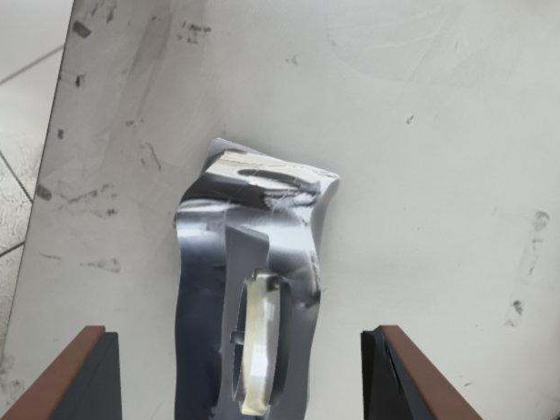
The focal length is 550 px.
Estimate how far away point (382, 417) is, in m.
0.105
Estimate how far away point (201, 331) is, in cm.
32.4
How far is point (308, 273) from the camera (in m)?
0.339
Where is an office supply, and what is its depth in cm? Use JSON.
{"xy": [255, 370], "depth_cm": 29.6}
